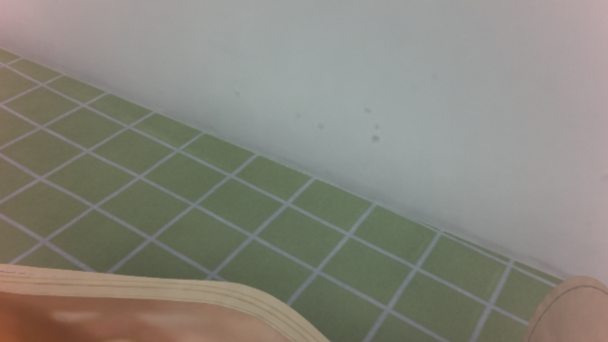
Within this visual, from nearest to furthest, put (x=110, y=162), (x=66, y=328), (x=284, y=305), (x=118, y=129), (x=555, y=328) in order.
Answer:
(x=555, y=328), (x=284, y=305), (x=66, y=328), (x=110, y=162), (x=118, y=129)

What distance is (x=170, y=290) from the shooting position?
18.0 centimetres

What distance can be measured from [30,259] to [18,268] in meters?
0.183

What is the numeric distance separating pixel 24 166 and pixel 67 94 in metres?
0.096

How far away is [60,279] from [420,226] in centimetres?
27.1

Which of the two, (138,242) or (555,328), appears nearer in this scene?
(555,328)

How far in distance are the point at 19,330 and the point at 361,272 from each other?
20.8 centimetres

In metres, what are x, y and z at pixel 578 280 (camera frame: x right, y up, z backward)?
(0.046, -0.018, -0.102)

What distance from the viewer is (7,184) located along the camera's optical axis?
402mm

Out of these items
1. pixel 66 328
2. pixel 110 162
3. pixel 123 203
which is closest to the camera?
pixel 66 328

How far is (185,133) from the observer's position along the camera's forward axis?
18.35 inches

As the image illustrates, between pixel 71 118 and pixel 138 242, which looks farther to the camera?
pixel 71 118

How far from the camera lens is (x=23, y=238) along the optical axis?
0.366 m

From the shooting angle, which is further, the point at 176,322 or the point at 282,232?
the point at 282,232

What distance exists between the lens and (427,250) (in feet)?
1.284

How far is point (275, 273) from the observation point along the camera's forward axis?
1.192 ft

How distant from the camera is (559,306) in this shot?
102 mm

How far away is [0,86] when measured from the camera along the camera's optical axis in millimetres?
493

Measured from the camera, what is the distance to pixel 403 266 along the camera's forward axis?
37.8cm

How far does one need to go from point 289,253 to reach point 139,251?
9.0cm

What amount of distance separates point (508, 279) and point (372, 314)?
94 millimetres

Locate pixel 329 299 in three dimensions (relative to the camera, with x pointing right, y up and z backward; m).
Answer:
(0.015, -0.074, -0.352)

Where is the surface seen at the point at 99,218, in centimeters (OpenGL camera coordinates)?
(-12.9, -3.0, -38.5)
